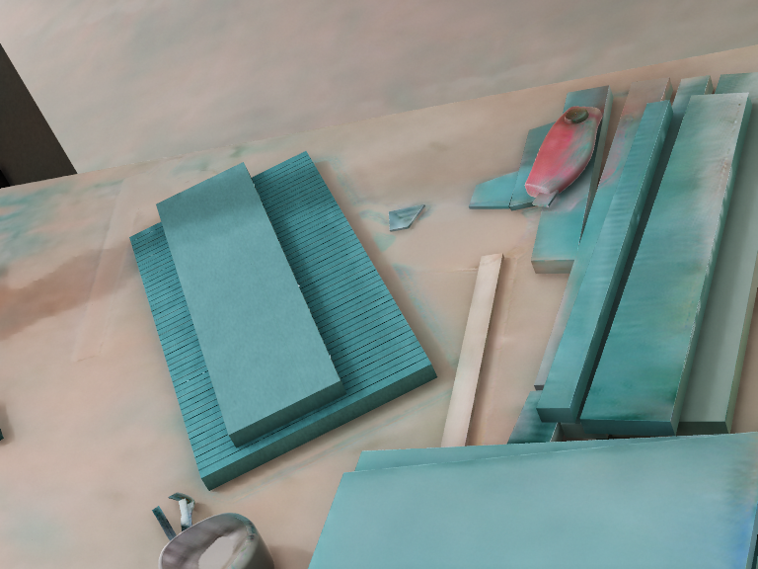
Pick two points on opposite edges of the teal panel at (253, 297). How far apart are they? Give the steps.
Actual size: about 10.3 cm
Edges: (193, 325), (296, 279)
Size in pixels = sqrt((296 - 193)^2 + (325 - 279)^2) = 113 px
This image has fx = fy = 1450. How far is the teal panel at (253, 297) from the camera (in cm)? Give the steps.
Depth = focal length * actual size / size in pixels = 1450 * 10.3 / 113 = 132.2 cm
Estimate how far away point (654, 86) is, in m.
1.38
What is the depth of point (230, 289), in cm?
133.8
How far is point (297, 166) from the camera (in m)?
1.49
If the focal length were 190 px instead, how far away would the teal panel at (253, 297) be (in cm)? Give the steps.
Depth = focal length * actual size / size in pixels = 190 * 10.3 / 113 = 17.3 cm
